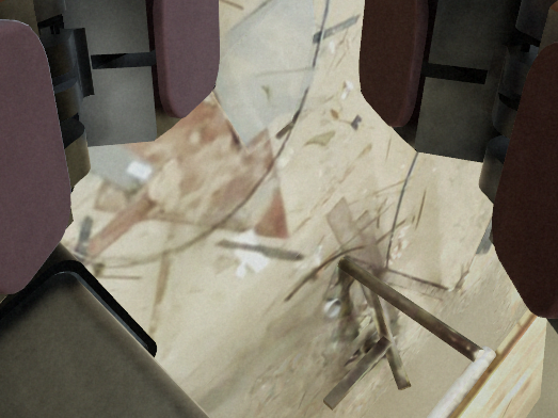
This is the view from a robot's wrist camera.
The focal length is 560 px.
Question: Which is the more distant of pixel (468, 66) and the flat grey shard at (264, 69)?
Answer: The flat grey shard at (264, 69).

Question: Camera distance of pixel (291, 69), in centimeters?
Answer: About 153.0cm.

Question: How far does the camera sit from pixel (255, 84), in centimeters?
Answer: About 146.2cm.

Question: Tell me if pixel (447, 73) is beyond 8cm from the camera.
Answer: Yep.

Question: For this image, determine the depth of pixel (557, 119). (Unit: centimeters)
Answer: About 6.2cm.

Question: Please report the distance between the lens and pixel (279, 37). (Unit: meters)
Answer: About 1.452m.

